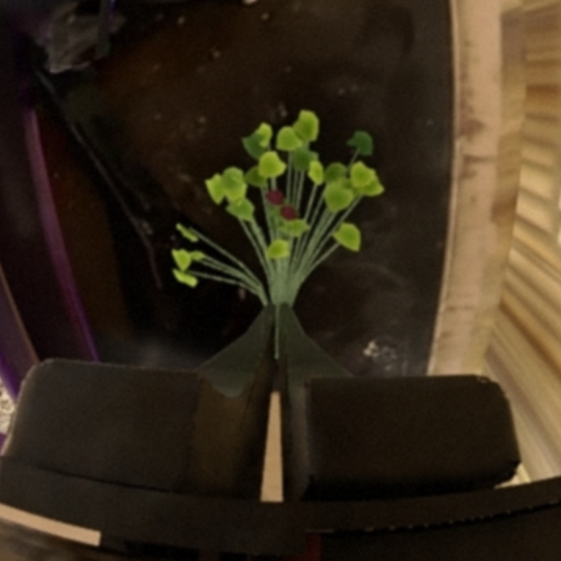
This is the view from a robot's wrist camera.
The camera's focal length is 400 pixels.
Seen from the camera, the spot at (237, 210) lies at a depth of 130 mm.
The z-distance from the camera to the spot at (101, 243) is 145 mm.
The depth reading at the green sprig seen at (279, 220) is 135 mm.
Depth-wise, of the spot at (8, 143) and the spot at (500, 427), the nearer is the spot at (500, 427).
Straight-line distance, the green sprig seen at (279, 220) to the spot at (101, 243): 70 mm.
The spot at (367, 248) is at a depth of 144 mm.
